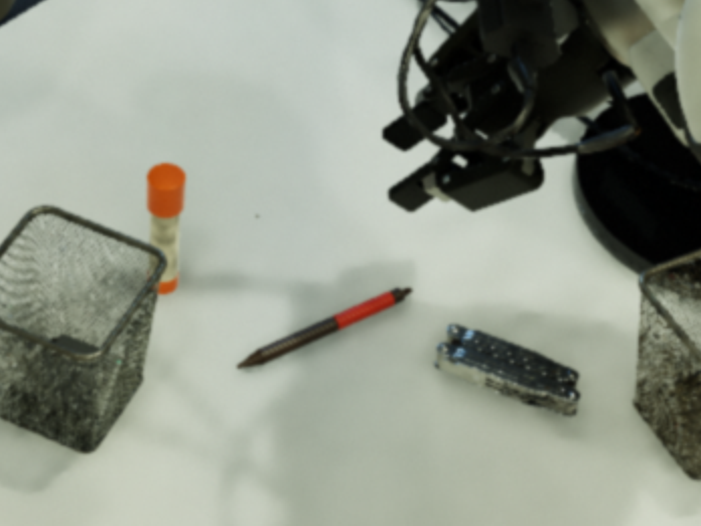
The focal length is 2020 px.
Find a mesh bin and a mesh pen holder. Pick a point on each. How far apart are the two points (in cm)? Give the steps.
Mesh bin: at (57, 396), depth ≈ 123.6 cm
Mesh pen holder: at (681, 414), depth ≈ 128.9 cm
Difference in the image plane ≈ 39.1 cm
Depth difference = 128.9 − 123.6 = 5.3 cm
Distance = √(difference in the image plane² + depth difference²) = √(39.1² + 5.3²) = 39.5 cm
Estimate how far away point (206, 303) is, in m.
1.33
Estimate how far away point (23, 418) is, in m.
1.25
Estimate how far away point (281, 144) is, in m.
1.45
